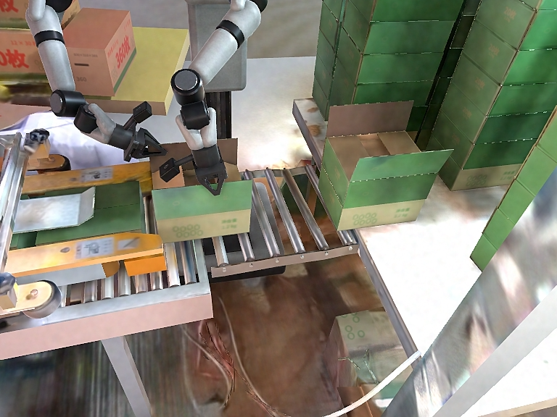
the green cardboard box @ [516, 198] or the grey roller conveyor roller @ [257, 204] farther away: The grey roller conveyor roller
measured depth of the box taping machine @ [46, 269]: 94.8 centimetres
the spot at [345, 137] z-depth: 116.0 centimetres
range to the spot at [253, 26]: 95.1 centimetres
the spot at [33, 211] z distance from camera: 104.3 centimetres
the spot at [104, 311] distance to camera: 97.2 centimetres
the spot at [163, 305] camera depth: 100.2 centimetres
